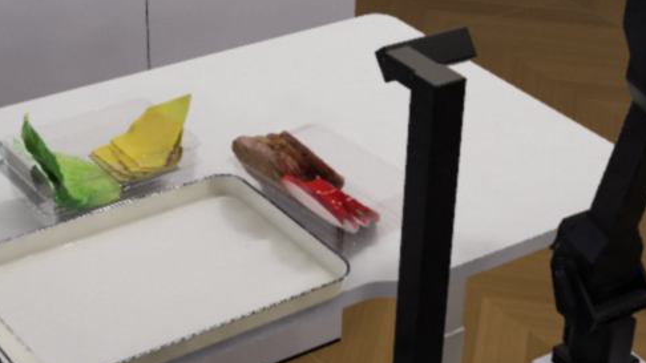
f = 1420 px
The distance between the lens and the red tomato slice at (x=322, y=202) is one hundred fifty-one centimetres.
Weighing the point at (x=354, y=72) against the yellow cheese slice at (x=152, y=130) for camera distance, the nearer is the yellow cheese slice at (x=152, y=130).
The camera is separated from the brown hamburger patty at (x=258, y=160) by one hundred fifty-eight centimetres.
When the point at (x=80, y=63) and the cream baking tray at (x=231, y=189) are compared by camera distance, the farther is the point at (x=80, y=63).
